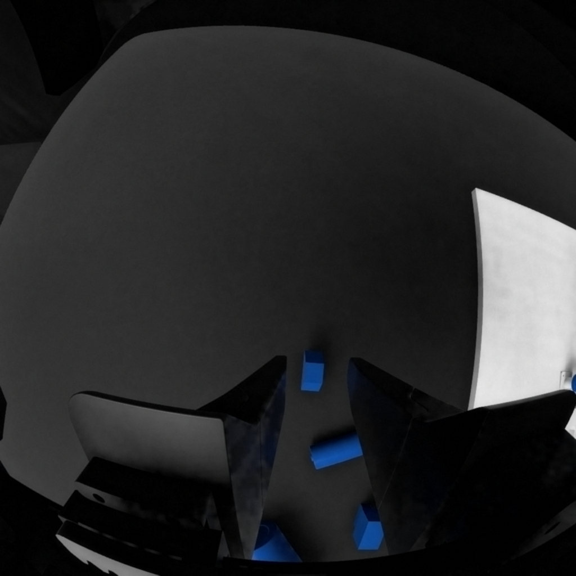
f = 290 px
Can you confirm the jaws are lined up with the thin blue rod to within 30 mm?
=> no
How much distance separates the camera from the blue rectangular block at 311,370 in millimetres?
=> 133 mm
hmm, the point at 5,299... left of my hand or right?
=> left
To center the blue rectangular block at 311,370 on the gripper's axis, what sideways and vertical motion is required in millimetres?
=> left by 1 mm, down by 13 mm
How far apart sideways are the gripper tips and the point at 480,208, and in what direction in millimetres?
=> right by 127 mm
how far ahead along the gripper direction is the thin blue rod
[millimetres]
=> 13 mm
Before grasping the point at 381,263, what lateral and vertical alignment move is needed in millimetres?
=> right by 45 mm, up by 31 mm
